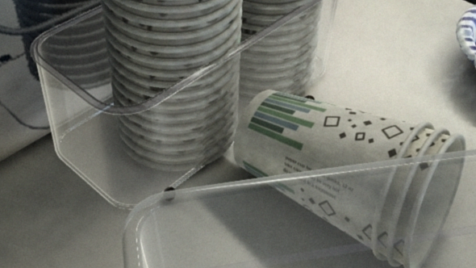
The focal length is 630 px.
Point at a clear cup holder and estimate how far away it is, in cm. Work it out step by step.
Pixel: (77, 67)
Opposite edges: (50, 124), (328, 53)
Size in the image = sqrt((328 - 50)^2 + (124 - 53)^2) = 287 px
True size ≈ 22.4 cm
Depth = focal length * true size / size in the image = 630 * 22.4 / 287 = 49.2 cm
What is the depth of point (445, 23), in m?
0.619
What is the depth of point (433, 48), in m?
0.585
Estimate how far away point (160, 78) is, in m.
0.397
